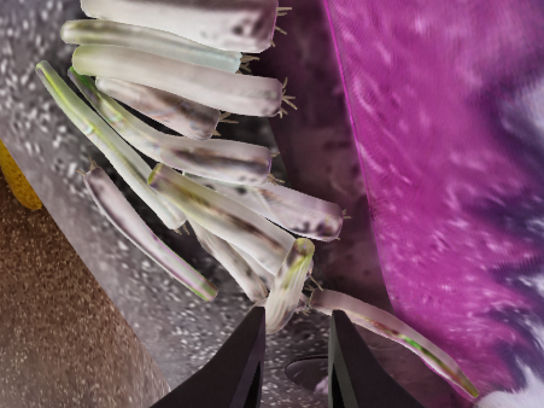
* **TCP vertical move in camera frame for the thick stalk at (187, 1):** up
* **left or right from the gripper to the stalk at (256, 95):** left
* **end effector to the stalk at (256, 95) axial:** 2.4 cm
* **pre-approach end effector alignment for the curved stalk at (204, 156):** left 2.8 cm; up 4.0 cm
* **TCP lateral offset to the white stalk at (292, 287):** left 0.2 cm
